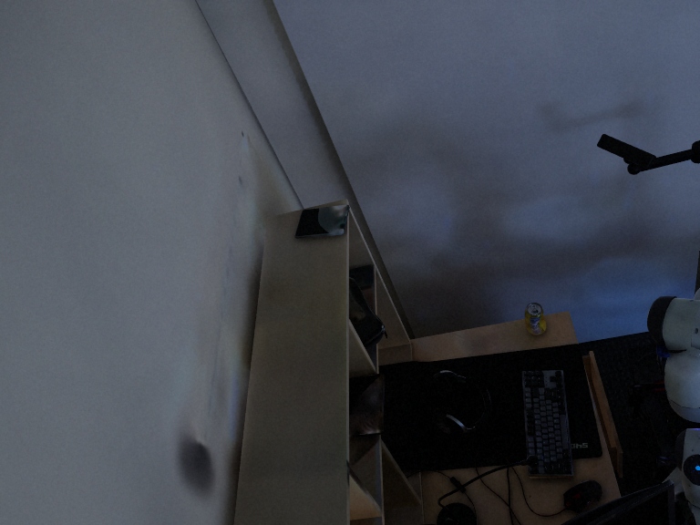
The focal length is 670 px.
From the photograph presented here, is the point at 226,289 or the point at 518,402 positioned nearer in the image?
the point at 226,289

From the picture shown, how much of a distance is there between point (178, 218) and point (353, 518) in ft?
2.692

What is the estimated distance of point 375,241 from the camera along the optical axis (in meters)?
2.573

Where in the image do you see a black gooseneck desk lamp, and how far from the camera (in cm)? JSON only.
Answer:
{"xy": [460, 517], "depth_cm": 200.4}

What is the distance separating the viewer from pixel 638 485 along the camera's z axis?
2.648 metres

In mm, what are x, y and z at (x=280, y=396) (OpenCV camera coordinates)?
(-163, 313, 1569)

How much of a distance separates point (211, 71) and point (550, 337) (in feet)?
4.645

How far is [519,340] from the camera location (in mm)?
2346

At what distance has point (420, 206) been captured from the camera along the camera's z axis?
2.431 m

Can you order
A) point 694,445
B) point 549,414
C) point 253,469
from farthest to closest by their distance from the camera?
point 549,414
point 694,445
point 253,469

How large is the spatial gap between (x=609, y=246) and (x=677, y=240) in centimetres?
25.5

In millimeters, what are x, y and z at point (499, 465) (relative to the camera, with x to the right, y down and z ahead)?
(468, 632, 2087)

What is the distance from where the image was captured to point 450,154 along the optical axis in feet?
7.380

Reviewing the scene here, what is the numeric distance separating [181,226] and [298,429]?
0.528 m

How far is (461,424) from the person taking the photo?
83.96 inches

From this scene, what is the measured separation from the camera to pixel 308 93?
212.9 cm

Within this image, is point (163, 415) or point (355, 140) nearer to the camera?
point (163, 415)

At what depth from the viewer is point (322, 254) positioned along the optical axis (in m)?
1.820
